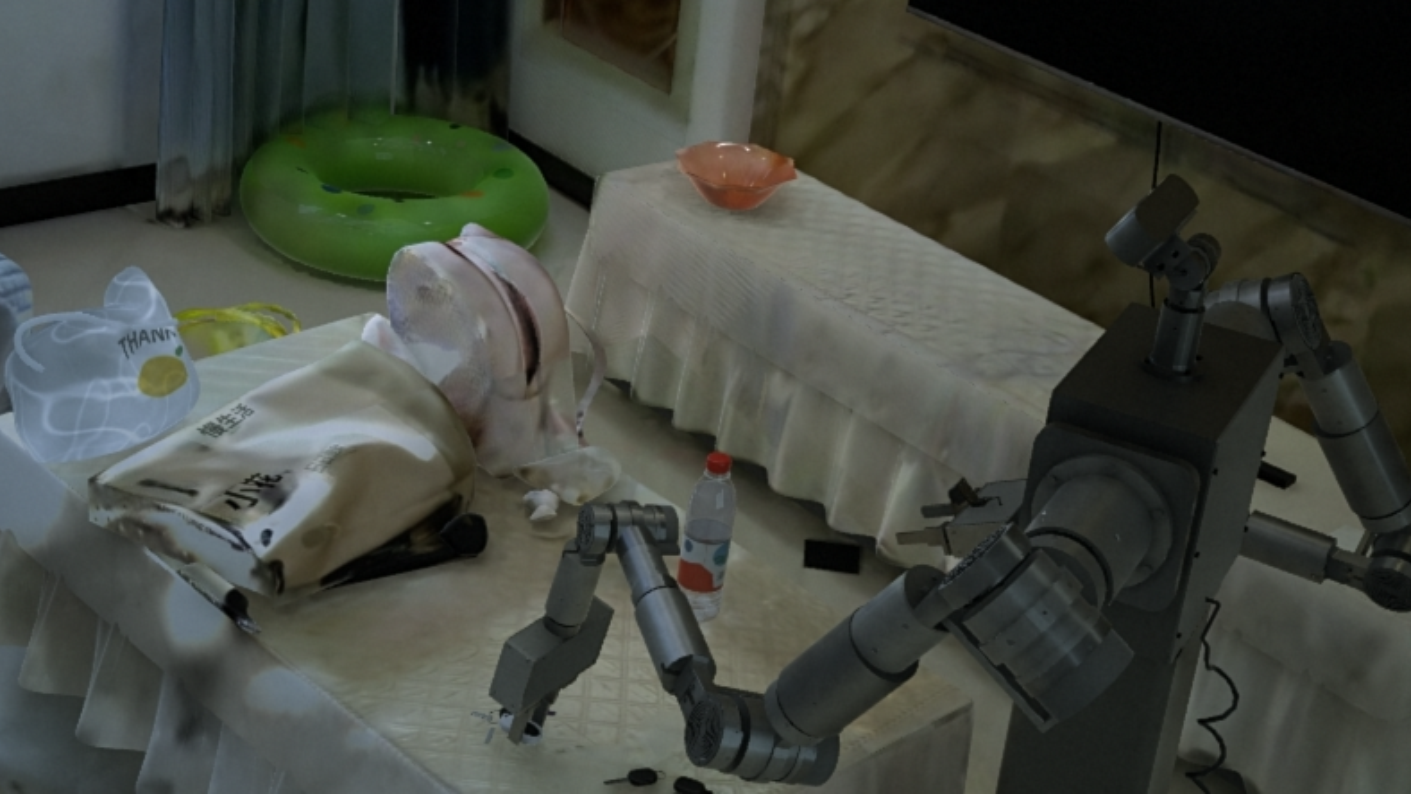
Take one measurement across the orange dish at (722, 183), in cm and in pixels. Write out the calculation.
Real size ≈ 20.4 cm
Edges: (680, 171), (793, 180)
Apparent size = √((793 − 680)² + (180 − 171)²) = 113 px
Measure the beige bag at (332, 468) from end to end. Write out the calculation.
Real size ≈ 44.0 cm
Edges: (171, 557), (450, 404)
Apparent size = √((450 − 171)² + (557 − 404)²) = 318 px
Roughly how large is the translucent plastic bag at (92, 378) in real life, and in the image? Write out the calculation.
Real size ≈ 25.6 cm
Edges: (14, 420), (178, 333)
Apparent size = √((178 − 14)² + (420 − 333)²) = 186 px
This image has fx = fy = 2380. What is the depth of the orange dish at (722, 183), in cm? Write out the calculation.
Distance from the camera = focal length × real size ÷ apparent size = 2380 × 20.4 ÷ 113 = 429.7 cm
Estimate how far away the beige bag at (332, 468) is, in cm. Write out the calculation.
Distance from the camera = focal length × real size ÷ apparent size = 2380 × 44.0 ÷ 318 = 329.3 cm
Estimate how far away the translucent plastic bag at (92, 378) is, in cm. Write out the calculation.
Distance from the camera = focal length × real size ÷ apparent size = 2380 × 25.6 ÷ 186 = 327.6 cm
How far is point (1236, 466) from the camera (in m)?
2.414
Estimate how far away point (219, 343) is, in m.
4.180
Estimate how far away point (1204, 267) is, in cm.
234.2
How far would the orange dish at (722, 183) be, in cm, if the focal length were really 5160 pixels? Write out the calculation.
Distance from the camera = focal length × real size ÷ apparent size = 5160 × 20.4 ÷ 113 = 931.5 cm
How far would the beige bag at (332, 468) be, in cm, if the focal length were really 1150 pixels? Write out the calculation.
Distance from the camera = focal length × real size ÷ apparent size = 1150 × 44.0 ÷ 318 = 159.1 cm
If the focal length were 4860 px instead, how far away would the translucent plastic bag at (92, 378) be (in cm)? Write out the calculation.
Distance from the camera = focal length × real size ÷ apparent size = 4860 × 25.6 ÷ 186 = 668.9 cm
